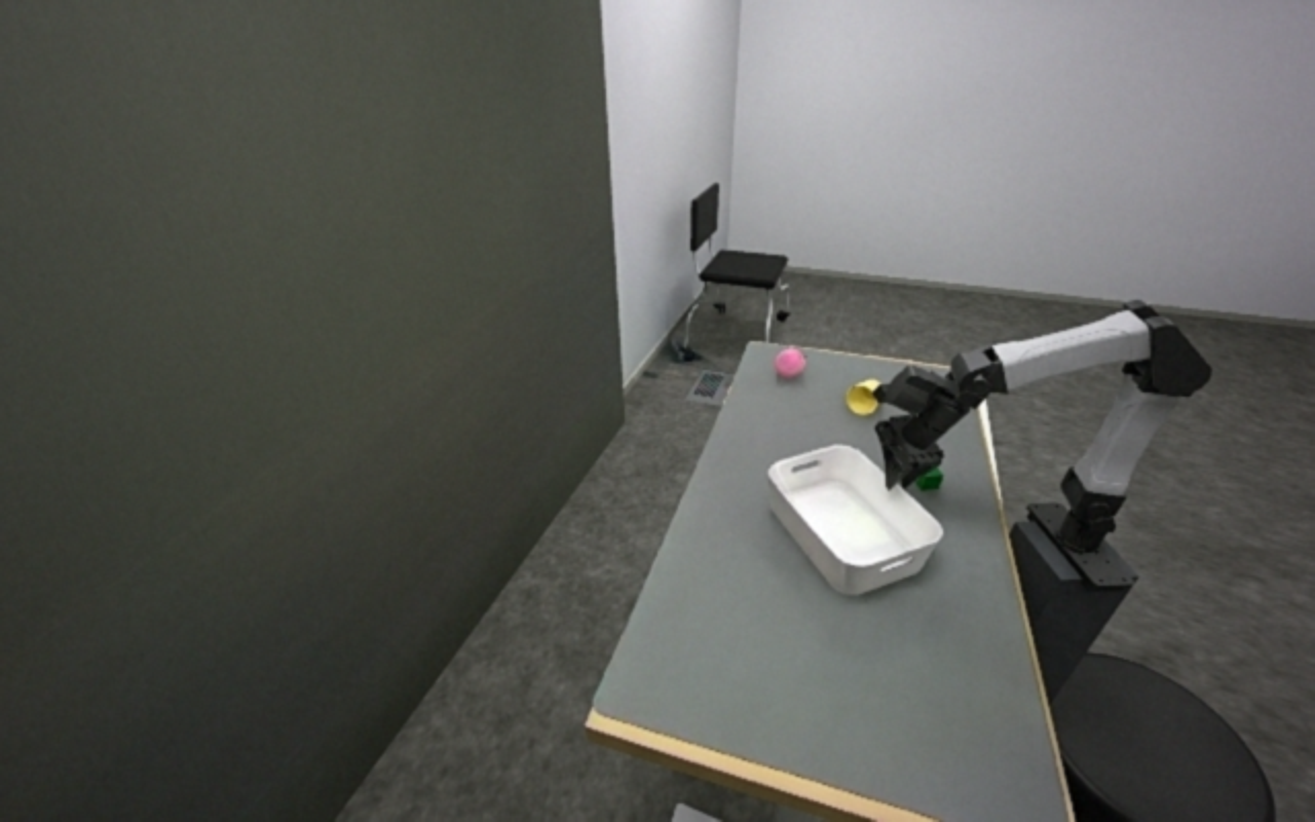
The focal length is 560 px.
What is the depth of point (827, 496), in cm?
115.0
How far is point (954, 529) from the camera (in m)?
1.073
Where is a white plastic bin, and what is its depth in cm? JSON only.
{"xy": [857, 557], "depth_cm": 101.5}
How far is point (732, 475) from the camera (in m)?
1.212
